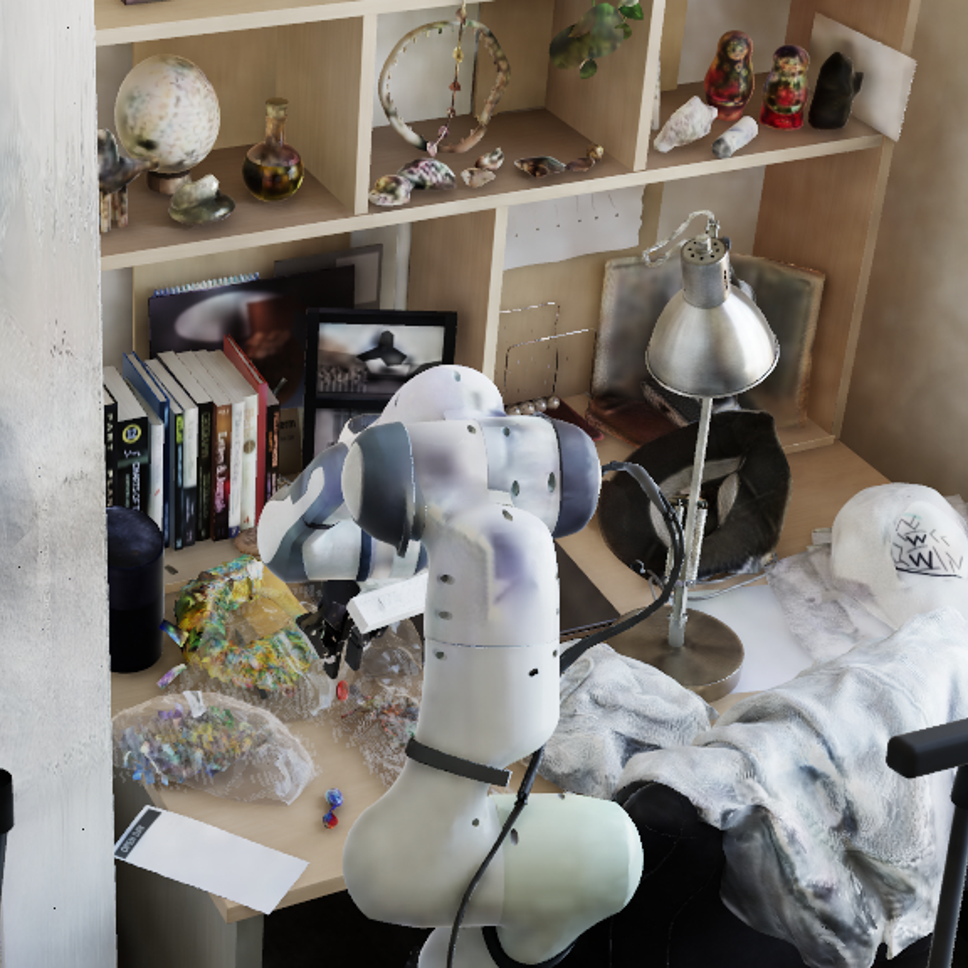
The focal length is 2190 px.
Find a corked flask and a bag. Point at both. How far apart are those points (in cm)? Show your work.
Corked flask: at (283, 170), depth: about 263.9 cm
Bag: at (182, 726), depth: about 246.4 cm
Gap in the image plane: about 66.1 cm
Depth gap = 263.9 - 246.4 = 17.5 cm
Total distance = sqrt(gap in the image plane^2 + depth gap^2) = sqrt(66.1^2 + 17.5^2) = 68.4 cm
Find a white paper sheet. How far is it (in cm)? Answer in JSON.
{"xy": [239, 878], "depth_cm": 235.0}
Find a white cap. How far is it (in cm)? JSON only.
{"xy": [910, 575], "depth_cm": 280.0}
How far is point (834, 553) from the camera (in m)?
2.869
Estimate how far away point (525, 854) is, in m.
1.810
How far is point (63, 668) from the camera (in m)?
2.158
